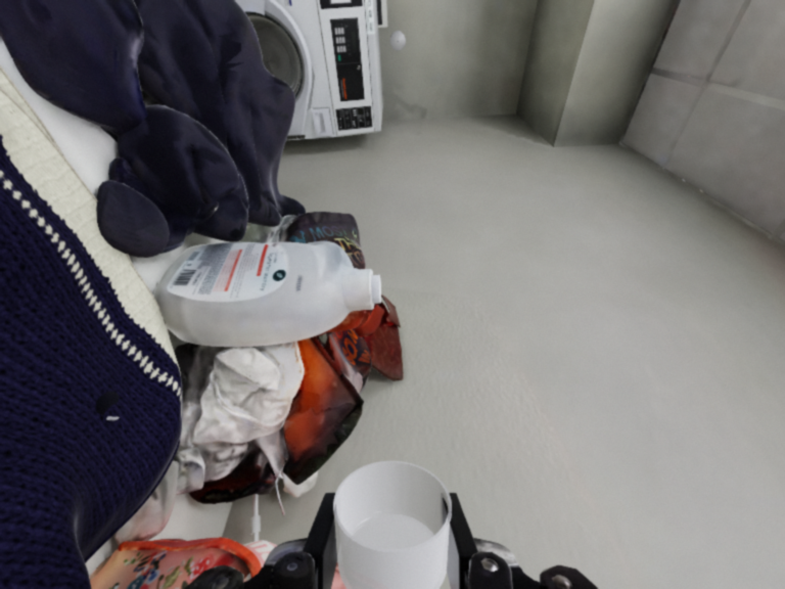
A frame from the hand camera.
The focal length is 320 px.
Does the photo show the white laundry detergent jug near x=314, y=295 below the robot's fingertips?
no
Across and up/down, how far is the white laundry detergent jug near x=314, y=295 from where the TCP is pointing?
left by 9.9 cm, up by 10.9 cm
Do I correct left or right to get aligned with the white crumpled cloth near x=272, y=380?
left
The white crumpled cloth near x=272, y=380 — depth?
42.1 cm
